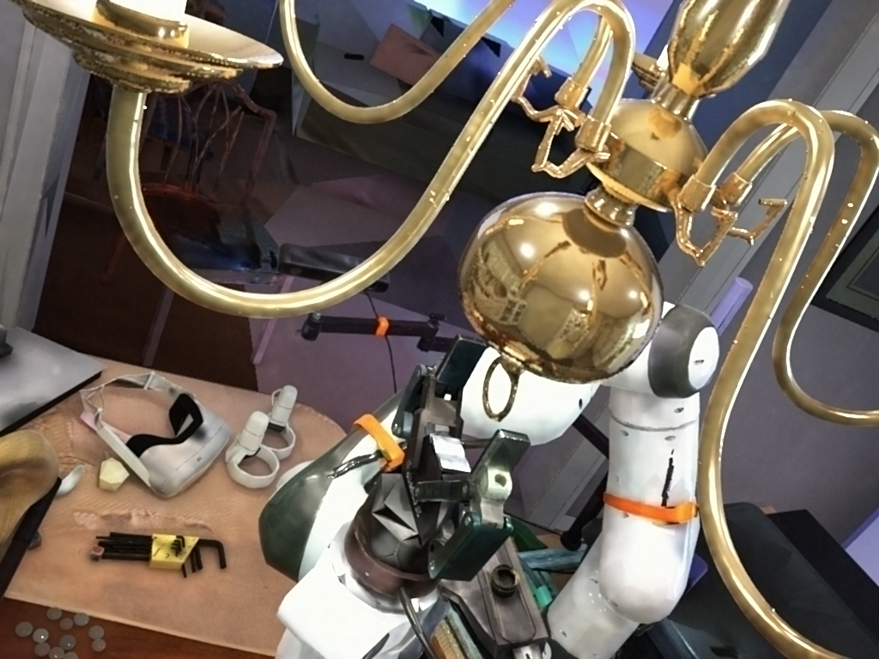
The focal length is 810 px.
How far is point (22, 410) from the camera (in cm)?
135.3
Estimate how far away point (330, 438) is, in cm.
168.1
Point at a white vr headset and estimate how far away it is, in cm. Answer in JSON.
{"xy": [196, 450], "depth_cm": 136.3}
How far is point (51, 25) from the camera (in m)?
0.216
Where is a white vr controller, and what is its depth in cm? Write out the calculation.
Position in the image: (245, 444)
Edges: (244, 428), (258, 487)
Apparent span = √((258 - 244)² + (487 - 428)²) = 61 px
True span ≈ 11.3 cm
Distance = focal length · true span / apparent span = 810 · 11.3 / 61 = 150.0 cm
